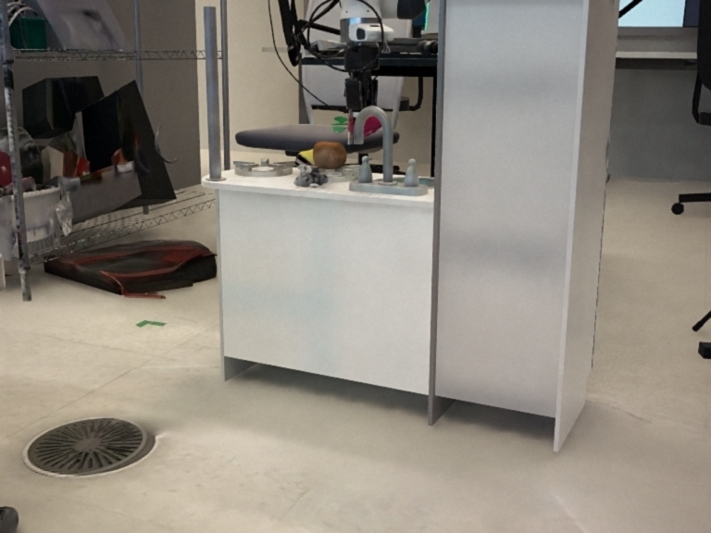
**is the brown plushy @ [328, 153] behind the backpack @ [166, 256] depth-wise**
nope

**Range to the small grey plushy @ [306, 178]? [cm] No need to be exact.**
169 cm

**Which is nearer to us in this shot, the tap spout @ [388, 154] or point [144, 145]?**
the tap spout @ [388, 154]

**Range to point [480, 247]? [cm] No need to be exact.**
153 cm

